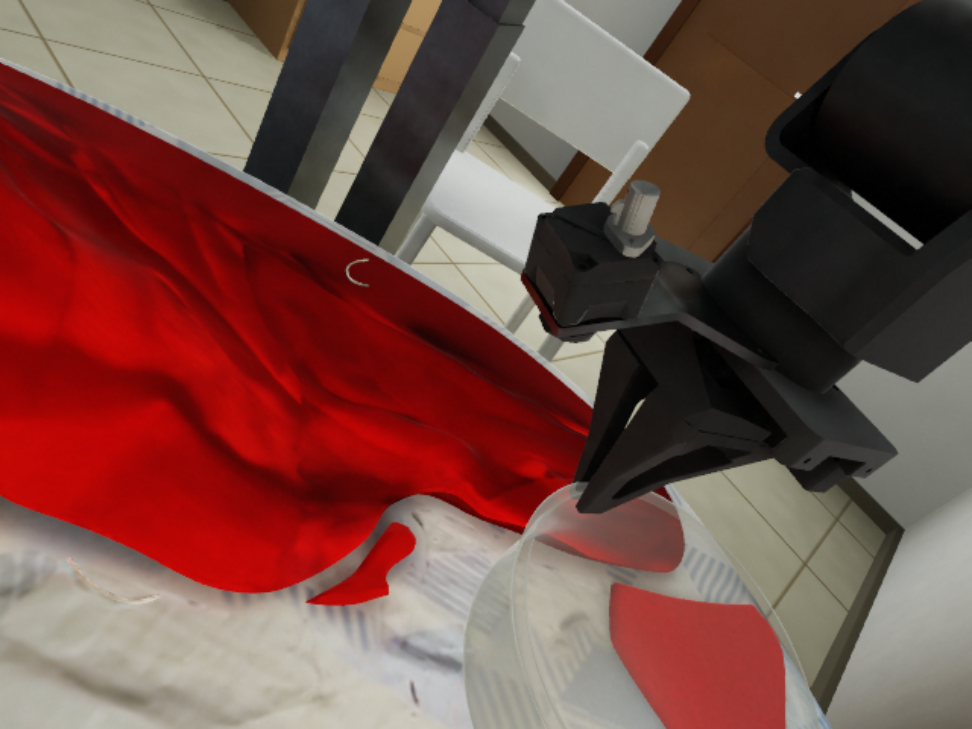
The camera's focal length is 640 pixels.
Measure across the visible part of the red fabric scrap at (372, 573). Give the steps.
Actual size ≈ 4.6 cm
Edges: (338, 605), (414, 535)
Size in the image = √((414 - 338)² + (605 - 535)²) = 103 px
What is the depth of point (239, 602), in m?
0.238
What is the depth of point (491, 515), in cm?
32.6
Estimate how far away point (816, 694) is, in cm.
150.1
